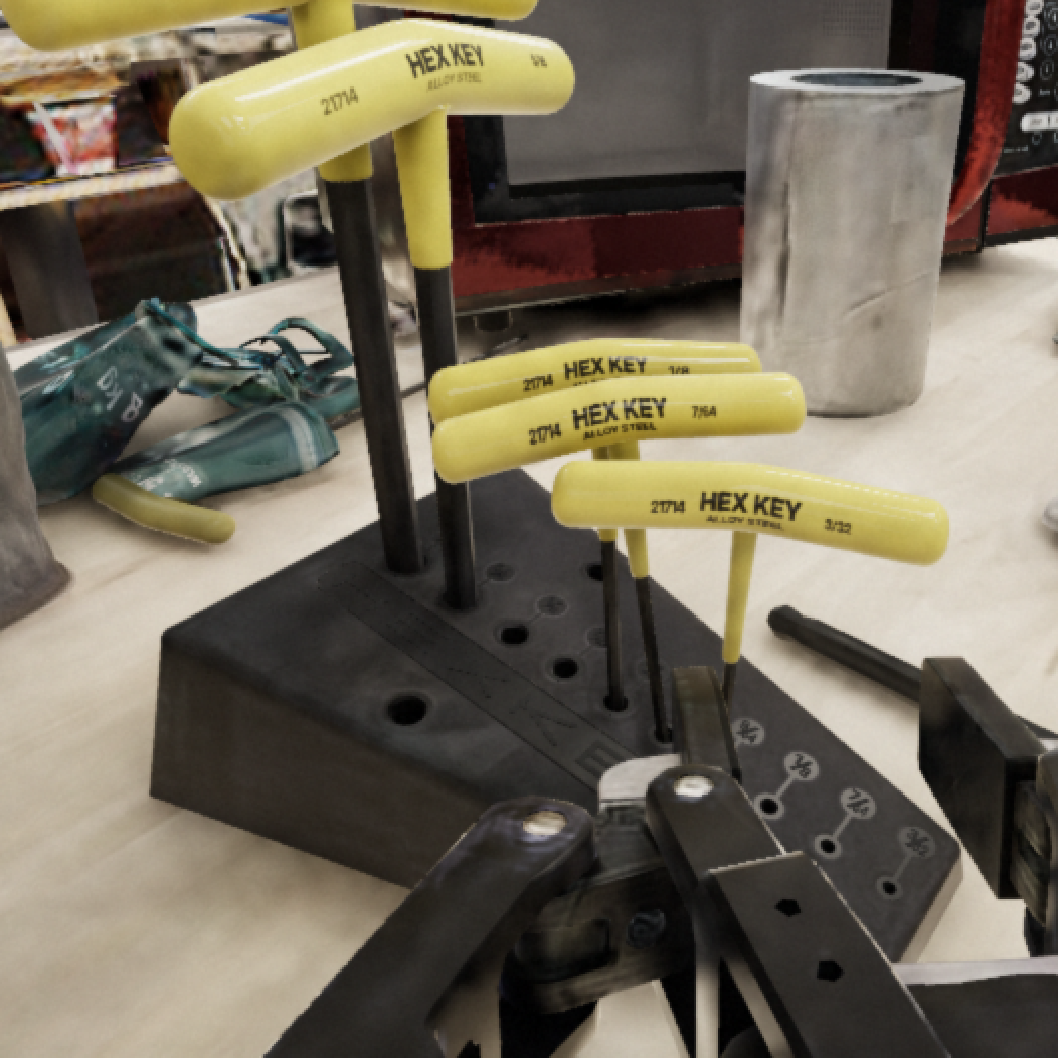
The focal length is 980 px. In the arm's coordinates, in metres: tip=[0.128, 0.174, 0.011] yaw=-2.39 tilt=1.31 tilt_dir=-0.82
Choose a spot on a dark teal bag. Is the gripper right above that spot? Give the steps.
Dark teal bag: at (282, 441)
Going straight down, the gripper lands at: (785, 1031)
Offset right in the picture ≈ -0.177 m
Offset up in the picture ≈ 0.269 m
Picture right, in the arm's axes = (cos(yaw), sin(yaw)) = (cos(-2.39), sin(-2.39)) = (-0.731, -0.683)
Picture up, in the arm's axes = (-sin(yaw), cos(yaw)) = (0.683, -0.731)
Move = offset right * picture right + offset up * picture up = -0.177 * (-0.731, -0.683) + 0.269 * (0.683, -0.731) = (0.313, -0.076) m
Goal = tip + move = (0.128, 0.174) + (0.313, -0.076) = (0.441, 0.098) m
Length of the move = sqrt(0.313^2 + (-0.076)^2) = 0.322 m
Lined up (within 0.02 m)? 0.322 >= 0.02, so no
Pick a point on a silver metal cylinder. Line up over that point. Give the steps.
Silver metal cylinder: at (843, 258)
Going straight down, the gripper lands at: (785, 1031)
Offset right in the picture ≈ 0.076 m
Offset up in the picture ≈ 0.314 m
Picture right, in the arm's axes = (cos(yaw), sin(yaw)) = (cos(-2.39), sin(-2.39)) = (-0.731, -0.683)
Picture up, in the arm's axes = (-sin(yaw), cos(yaw)) = (0.683, -0.731)
Move = offset right * picture right + offset up * picture up = 0.076 * (-0.731, -0.683) + 0.314 * (0.683, -0.731) = (0.159, -0.281) m
Goal = tip + move = (0.128, 0.174) + (0.159, -0.281) = (0.287, -0.107) m
Length of the move = sqrt(0.159^2 + (-0.281)^2) = 0.323 m
Lined up to begin with (within 0.02 m)? 0.323 >= 0.02, so no
